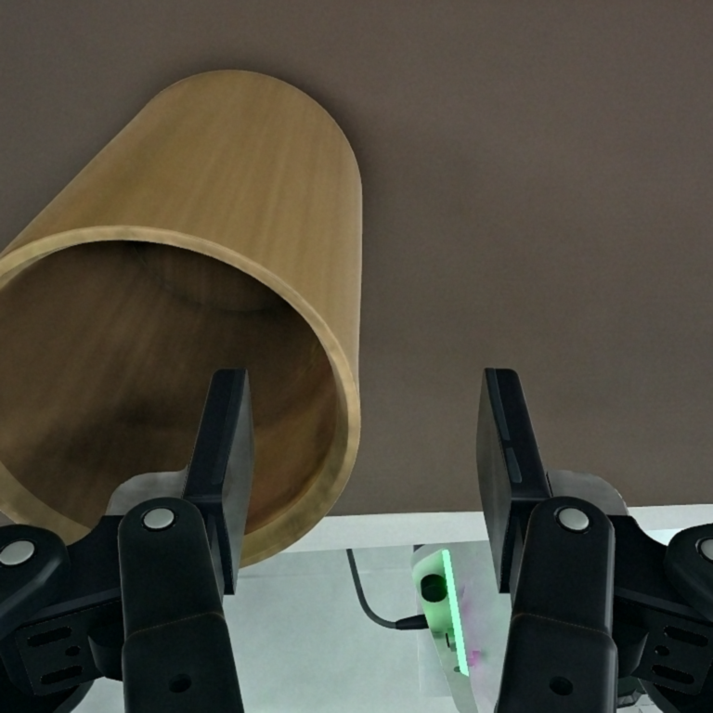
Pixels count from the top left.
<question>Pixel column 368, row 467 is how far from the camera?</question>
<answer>324 millimeters</answer>
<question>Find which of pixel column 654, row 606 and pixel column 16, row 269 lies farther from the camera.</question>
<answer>pixel column 16, row 269</answer>
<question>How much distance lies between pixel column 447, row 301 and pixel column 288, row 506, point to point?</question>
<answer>137 millimeters</answer>
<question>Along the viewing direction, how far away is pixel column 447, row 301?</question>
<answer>285 millimeters</answer>
